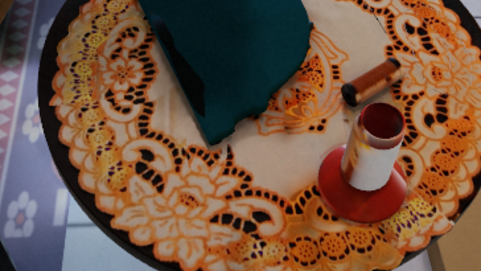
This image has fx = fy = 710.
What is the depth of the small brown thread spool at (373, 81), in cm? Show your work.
Physical size ≈ 6.4 cm
Edge pixels: (342, 100), (402, 64)
Size in pixels = √((402 - 342)² + (100 - 64)²) = 70 px
Depth = focal length · physical size / size in pixels = 710 · 6.4 / 70 = 64.9 cm
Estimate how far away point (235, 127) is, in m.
0.614
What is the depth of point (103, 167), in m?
0.578
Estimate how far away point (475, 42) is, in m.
0.706
